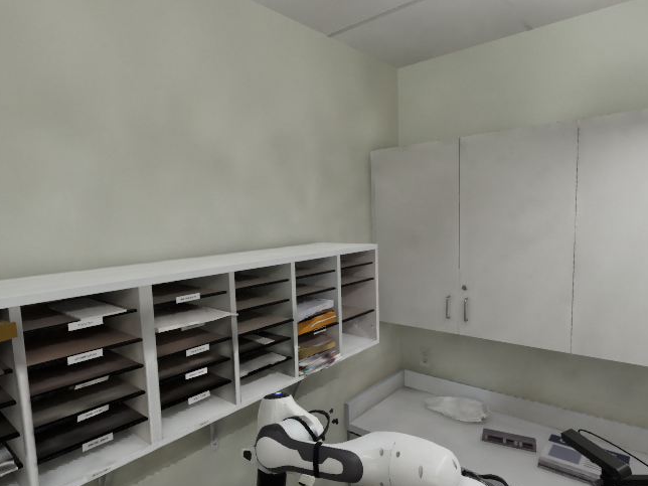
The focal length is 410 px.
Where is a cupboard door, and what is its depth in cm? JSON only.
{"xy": [500, 207], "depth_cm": 175.7}
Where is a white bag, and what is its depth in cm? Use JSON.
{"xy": [453, 408], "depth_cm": 211.3}
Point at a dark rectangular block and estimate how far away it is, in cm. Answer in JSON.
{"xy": [518, 442], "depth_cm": 184.0}
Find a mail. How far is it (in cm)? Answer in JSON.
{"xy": [183, 317], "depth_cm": 107.6}
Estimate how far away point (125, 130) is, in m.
1.210
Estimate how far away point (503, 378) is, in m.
2.133
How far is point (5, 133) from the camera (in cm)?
99.5
